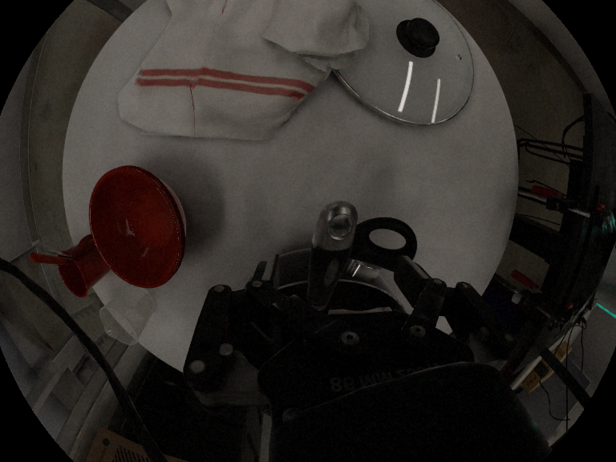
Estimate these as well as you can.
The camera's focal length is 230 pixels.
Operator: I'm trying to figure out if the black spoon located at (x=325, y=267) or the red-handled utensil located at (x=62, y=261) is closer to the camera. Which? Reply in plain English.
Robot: I'd say the black spoon.
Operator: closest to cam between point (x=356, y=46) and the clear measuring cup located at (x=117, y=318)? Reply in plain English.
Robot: That would be point (x=356, y=46).
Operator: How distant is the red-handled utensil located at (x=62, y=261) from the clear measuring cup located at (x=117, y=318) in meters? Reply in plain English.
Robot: 0.149 meters
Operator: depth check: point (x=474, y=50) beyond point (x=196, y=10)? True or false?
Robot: true
